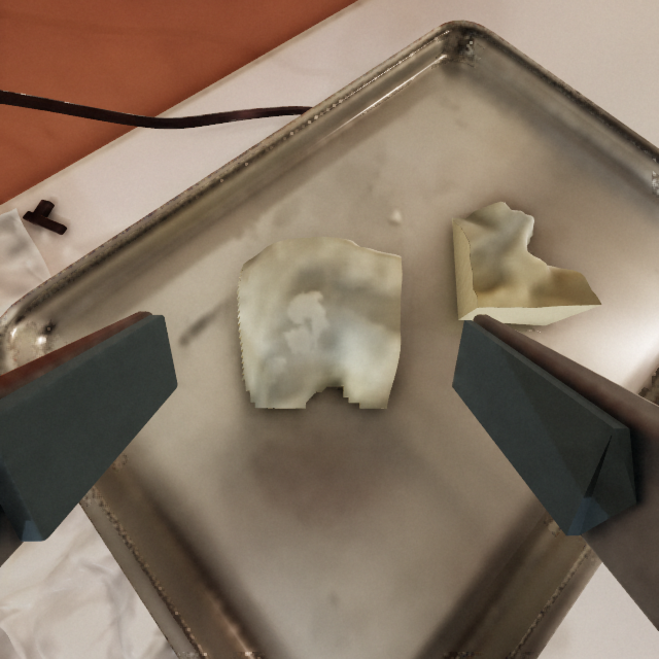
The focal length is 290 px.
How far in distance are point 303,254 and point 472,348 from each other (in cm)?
6.3

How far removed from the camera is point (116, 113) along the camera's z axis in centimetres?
12.6

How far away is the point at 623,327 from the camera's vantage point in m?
0.15

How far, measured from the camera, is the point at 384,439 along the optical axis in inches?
5.19

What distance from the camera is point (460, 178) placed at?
0.17 m

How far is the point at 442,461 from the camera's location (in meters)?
0.13

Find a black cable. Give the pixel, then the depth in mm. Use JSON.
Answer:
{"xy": [4, 96], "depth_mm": 108}

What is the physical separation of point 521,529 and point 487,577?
24 mm

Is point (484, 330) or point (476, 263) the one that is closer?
point (484, 330)

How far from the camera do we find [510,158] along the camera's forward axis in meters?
0.18

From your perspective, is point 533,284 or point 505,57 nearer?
point 533,284

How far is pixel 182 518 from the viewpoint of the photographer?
0.396 ft

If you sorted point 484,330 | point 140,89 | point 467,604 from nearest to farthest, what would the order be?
point 484,330 < point 467,604 < point 140,89

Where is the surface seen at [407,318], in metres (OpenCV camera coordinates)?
(0.039, -0.005, 0.148)

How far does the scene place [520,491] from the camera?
128 millimetres

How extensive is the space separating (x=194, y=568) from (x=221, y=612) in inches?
0.74

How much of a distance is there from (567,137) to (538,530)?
223 mm

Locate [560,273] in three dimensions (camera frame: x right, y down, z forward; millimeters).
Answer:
(107, -26, 135)
